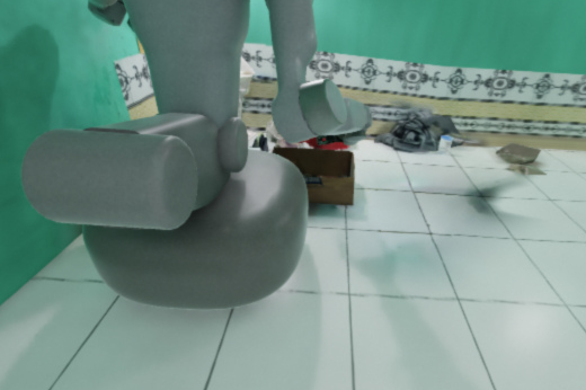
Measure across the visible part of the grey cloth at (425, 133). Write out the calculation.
Real size ≈ 51.4 cm
Edges: (374, 138), (458, 131)
Size in the image = √((458 − 374)² + (138 − 131)²) = 84 px
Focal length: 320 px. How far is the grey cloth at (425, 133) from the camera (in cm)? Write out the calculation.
Distance from the camera = focal length × real size / size in the image = 320 × 51.4 / 84 = 195.8 cm
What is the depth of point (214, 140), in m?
0.739
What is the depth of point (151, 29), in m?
0.648
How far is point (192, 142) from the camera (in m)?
0.618
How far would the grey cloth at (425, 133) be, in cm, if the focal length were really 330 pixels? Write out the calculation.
Distance from the camera = focal length × real size / size in the image = 330 × 51.4 / 84 = 201.9 cm
